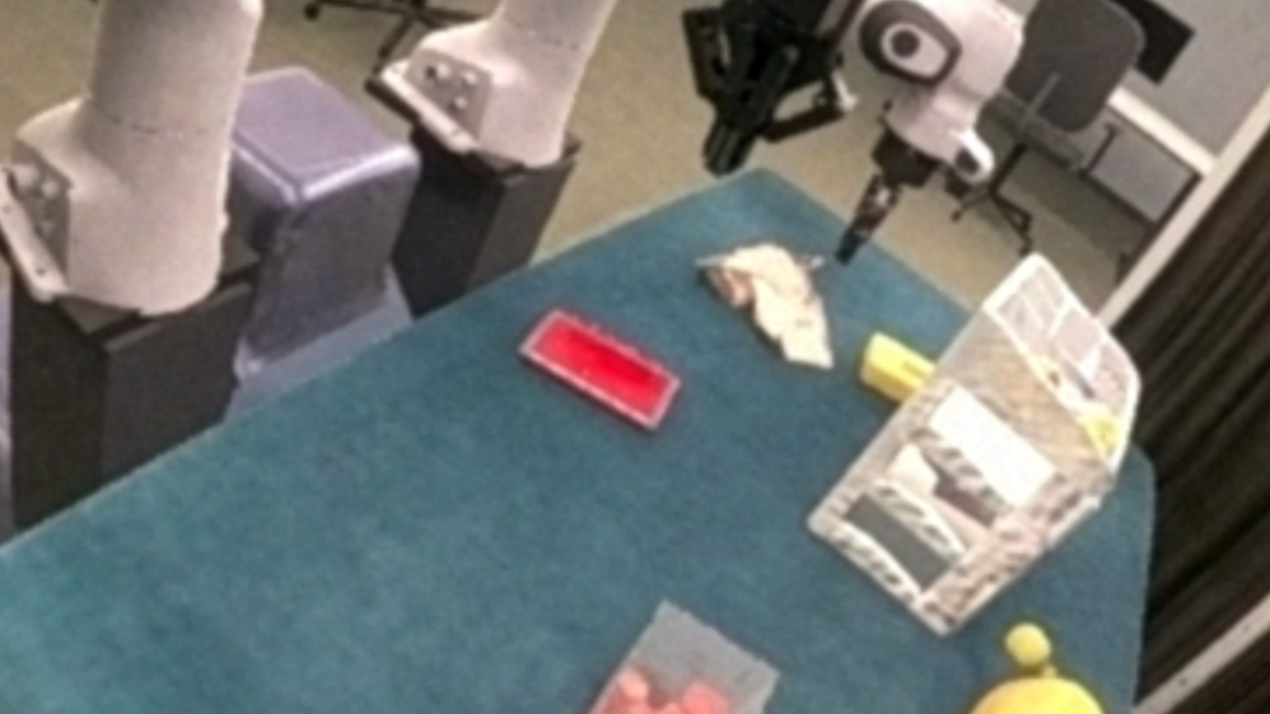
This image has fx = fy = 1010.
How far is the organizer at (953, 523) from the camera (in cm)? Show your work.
True size ≈ 16.5 cm
Edge pixels: (916, 387), (1084, 521)
Size in pixels = √((1084 − 916)² + (521 − 387)²) = 215 px
Distance from the camera = focal length × true size / size in pixels = 1010 × 16.5 / 215 = 77.5 cm
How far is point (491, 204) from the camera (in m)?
1.043
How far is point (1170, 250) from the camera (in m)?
1.223
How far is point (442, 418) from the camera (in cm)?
72.2
